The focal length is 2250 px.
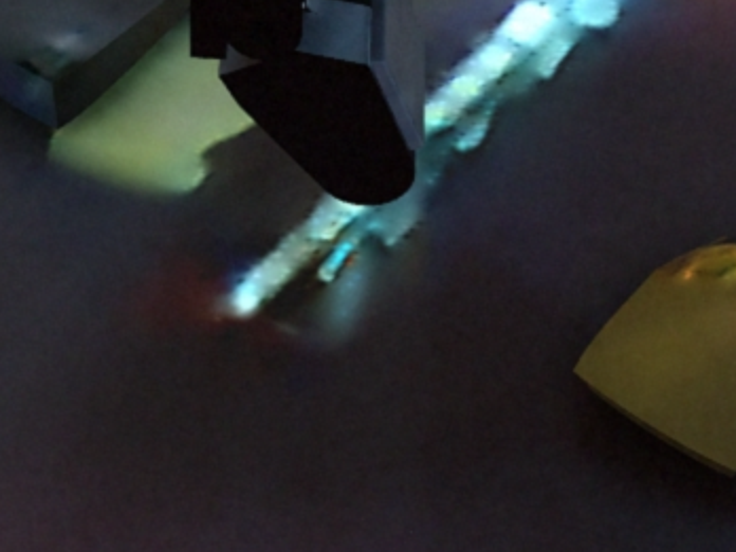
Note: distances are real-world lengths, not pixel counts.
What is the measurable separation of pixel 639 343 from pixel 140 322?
8.5cm

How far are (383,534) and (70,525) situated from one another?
49 millimetres

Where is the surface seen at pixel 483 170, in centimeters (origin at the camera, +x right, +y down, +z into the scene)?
(2.1, -2.0, 41.5)

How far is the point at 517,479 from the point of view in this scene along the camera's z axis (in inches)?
14.07

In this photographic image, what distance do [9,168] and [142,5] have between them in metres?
0.046

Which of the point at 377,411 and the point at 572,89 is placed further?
the point at 572,89

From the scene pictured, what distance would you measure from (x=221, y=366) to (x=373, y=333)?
0.027m

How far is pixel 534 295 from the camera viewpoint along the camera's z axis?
390 millimetres

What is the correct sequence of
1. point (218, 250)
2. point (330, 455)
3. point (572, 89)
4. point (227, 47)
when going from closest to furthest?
1. point (227, 47)
2. point (330, 455)
3. point (218, 250)
4. point (572, 89)

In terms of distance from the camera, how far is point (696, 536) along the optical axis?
348 millimetres

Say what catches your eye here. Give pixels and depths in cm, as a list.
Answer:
- dark grey block (108, 17): 43.7 cm

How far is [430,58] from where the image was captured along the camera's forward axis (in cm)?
44.1

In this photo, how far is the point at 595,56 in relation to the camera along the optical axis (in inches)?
17.38

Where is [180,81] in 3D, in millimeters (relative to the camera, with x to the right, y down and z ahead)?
(-36, -38, 437)

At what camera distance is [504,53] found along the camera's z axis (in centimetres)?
44.2

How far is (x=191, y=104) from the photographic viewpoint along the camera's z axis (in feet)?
1.415

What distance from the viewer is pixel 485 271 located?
0.394 metres

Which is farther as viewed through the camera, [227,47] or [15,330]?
[15,330]
